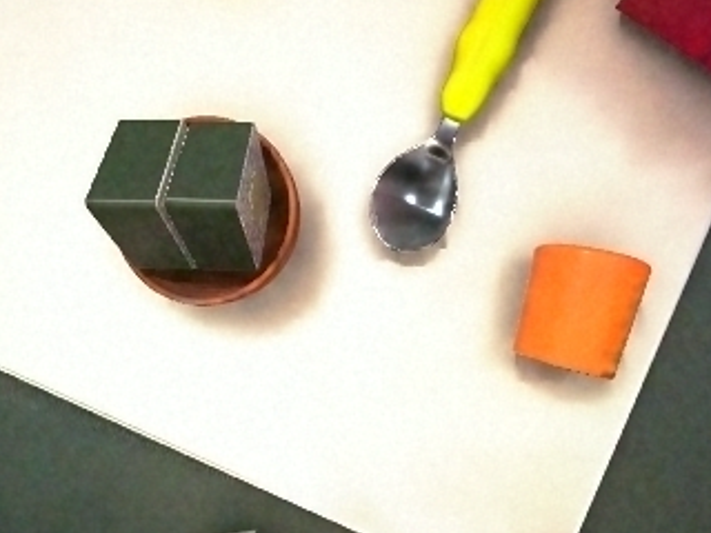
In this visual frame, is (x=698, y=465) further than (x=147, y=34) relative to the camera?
No

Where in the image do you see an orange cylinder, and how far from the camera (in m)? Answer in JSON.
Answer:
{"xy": [598, 323], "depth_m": 0.138}

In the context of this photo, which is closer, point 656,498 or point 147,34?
point 656,498

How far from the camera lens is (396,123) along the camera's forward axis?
0.593 feet

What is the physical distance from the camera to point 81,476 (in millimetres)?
182

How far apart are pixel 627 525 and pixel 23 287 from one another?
268 mm

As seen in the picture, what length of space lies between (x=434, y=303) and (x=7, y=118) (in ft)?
0.652

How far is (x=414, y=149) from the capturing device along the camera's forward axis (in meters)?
0.172

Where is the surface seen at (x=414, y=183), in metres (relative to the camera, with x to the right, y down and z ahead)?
(0.023, -0.032, 0.176)

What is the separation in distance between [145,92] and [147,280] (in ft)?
0.287

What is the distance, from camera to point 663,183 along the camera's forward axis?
0.174 m

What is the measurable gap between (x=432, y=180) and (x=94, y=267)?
0.475 ft

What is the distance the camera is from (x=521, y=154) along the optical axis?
0.177 metres

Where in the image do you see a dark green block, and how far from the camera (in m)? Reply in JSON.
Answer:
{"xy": [123, 183], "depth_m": 0.127}

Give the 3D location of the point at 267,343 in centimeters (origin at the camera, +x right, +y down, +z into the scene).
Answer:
(-3.6, 3.2, 17.6)

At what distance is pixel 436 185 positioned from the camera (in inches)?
6.91

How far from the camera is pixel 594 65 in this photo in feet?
0.587

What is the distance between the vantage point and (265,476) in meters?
0.172
